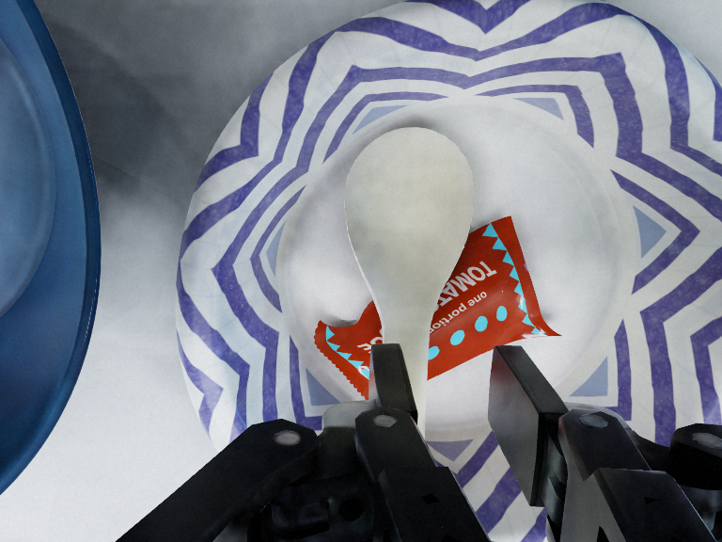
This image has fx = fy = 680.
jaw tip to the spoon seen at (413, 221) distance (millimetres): 47
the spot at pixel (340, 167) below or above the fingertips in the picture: above
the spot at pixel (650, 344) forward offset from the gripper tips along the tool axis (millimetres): 19
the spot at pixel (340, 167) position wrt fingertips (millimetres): 25 to the left, 49 up, 34 forward
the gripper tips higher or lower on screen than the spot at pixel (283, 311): lower
